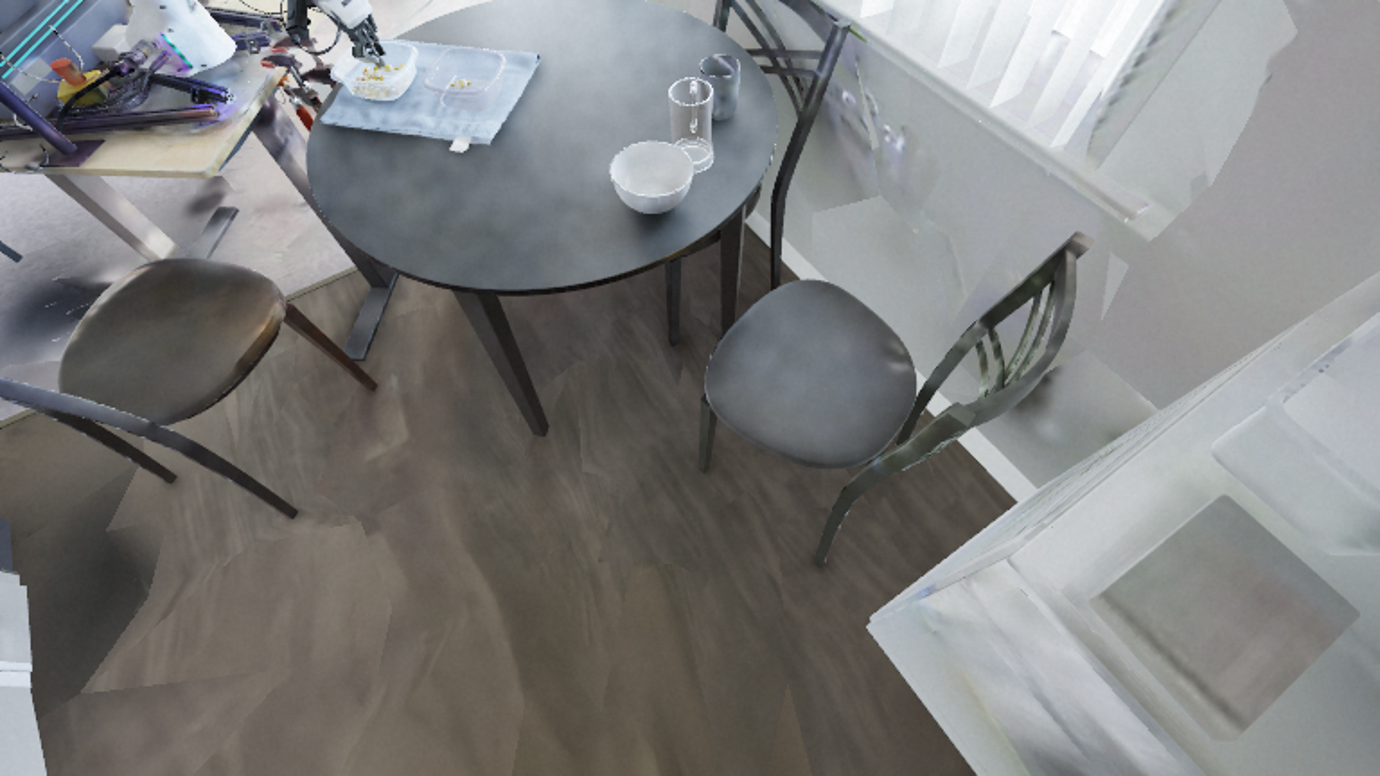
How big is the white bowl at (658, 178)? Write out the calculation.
True size ≈ 16.1 cm
Edges: (610, 177), (691, 177)
Size in the image = 691 - 610 = 81 px
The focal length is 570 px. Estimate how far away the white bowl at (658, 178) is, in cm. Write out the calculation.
Distance from the camera = focal length · true size / size in the image = 570 · 16.1 / 81 = 113.3 cm
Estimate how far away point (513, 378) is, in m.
1.444
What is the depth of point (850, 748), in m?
1.334
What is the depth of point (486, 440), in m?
1.734
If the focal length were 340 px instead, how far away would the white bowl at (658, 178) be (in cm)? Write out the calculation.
Distance from the camera = focal length · true size / size in the image = 340 · 16.1 / 81 = 67.6 cm
